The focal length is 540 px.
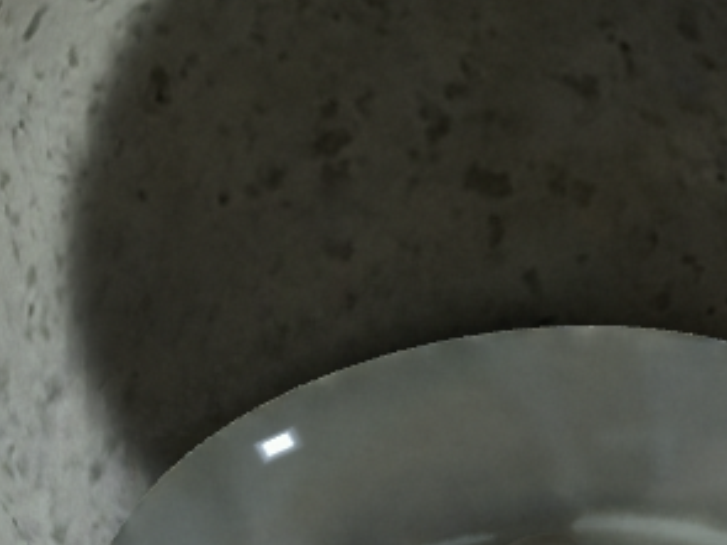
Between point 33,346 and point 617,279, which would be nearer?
point 617,279

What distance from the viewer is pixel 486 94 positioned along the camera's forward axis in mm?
100

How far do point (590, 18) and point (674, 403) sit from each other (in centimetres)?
7.8

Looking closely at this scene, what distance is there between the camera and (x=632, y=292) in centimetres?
9.3

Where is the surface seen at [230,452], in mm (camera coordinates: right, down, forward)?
(-23, 29, 84)

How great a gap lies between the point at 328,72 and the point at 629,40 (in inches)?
2.45

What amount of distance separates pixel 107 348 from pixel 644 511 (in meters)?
0.11

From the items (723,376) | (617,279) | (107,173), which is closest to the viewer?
(723,376)

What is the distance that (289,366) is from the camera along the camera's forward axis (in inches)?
4.10

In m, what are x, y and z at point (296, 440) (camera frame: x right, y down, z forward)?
(-0.011, 0.026, 0.083)

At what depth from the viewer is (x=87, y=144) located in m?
0.12

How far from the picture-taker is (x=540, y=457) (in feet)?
0.26

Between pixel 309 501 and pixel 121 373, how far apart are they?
55mm

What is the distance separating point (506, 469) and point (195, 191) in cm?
8.1

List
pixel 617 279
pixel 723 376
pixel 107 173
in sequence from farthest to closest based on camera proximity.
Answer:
1. pixel 107 173
2. pixel 617 279
3. pixel 723 376

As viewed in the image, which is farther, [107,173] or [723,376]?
[107,173]

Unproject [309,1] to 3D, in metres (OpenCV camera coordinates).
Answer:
(-0.014, -0.059, 0.108)

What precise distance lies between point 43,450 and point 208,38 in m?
0.10

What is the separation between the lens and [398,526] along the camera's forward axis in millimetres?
83

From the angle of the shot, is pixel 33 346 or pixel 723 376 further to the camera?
pixel 33 346

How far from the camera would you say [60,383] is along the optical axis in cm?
11.4

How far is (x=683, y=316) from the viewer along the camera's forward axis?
3.58 inches

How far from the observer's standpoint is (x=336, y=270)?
0.339 ft
